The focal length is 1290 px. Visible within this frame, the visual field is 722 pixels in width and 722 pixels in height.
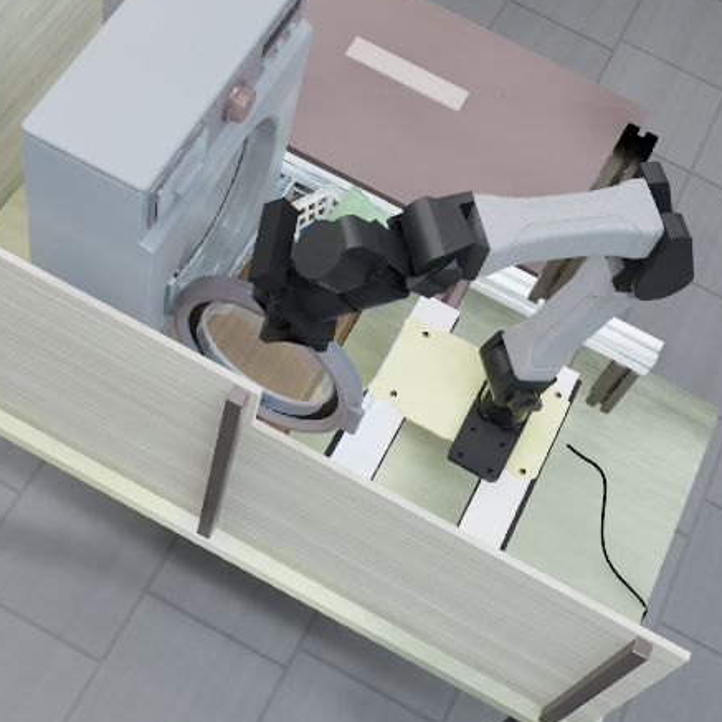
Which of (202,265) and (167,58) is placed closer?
(167,58)

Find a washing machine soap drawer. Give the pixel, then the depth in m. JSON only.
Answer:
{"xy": [184, 179], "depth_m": 1.313}

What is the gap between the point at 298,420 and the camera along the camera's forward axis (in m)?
1.536

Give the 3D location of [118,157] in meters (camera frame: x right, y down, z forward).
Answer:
(-0.237, -0.199, 1.249)

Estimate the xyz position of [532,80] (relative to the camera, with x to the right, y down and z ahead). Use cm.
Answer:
(29.6, -48.5, 222.5)

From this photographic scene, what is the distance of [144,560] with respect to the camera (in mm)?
2454

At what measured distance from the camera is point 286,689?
2.391m

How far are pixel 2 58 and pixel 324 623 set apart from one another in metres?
1.270

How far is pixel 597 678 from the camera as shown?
150.3 cm

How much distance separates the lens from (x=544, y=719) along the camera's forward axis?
1.680 metres

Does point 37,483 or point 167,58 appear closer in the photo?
point 167,58

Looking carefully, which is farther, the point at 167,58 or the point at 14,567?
the point at 14,567

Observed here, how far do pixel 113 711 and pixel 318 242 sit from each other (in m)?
1.417

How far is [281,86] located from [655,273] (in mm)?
498

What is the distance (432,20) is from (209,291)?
103.3cm

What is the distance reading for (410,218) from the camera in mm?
1201

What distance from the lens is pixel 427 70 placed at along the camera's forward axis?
7.186 ft

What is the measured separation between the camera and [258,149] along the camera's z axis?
1641 mm
